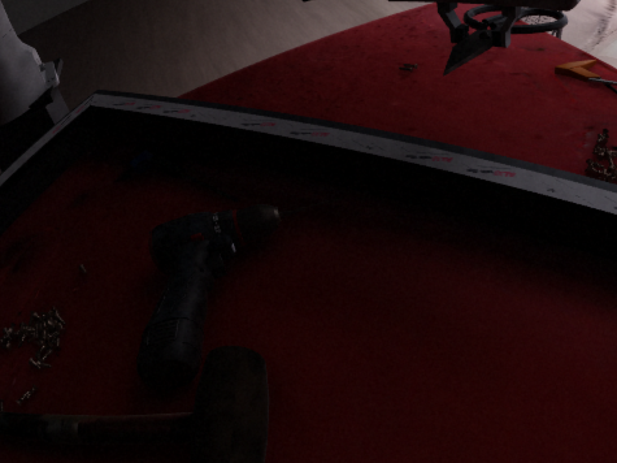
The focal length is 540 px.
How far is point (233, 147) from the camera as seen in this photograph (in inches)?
27.45

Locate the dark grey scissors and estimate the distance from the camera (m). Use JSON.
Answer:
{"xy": [485, 39], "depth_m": 0.498}

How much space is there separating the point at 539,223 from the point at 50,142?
2.346ft

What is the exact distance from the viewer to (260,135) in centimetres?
66.3

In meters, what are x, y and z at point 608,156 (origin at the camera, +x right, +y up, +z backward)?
(0.334, 0.092, -0.547)

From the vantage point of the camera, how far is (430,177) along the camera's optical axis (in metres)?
0.544

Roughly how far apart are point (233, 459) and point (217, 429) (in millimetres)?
25

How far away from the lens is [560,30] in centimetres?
201.7

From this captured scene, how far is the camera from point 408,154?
21.17 inches

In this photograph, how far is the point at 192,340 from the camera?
18.35 inches

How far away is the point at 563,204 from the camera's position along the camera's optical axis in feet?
1.546

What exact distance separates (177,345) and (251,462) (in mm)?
131

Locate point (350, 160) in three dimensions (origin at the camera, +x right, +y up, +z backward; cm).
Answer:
(4.5, 7.8, -59.6)

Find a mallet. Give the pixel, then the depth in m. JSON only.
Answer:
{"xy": [237, 393], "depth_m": 0.393}

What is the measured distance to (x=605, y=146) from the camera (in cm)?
56.2

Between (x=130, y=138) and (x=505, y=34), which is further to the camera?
(x=130, y=138)

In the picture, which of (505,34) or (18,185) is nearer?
(505,34)

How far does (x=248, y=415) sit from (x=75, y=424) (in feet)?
0.587

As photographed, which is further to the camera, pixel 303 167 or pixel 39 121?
pixel 39 121
